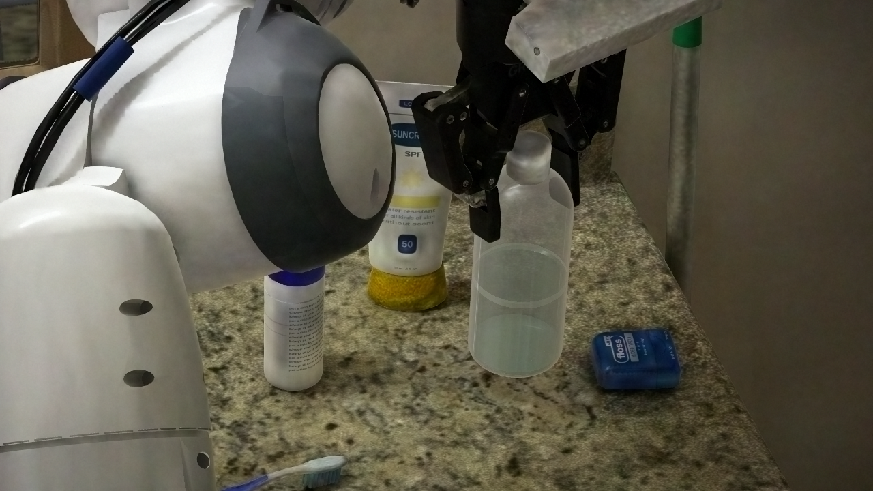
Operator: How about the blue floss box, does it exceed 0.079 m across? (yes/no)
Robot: no
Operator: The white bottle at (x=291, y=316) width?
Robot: approximately 0.04 m
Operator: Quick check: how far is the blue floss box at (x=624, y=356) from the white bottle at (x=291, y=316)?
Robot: approximately 0.21 m
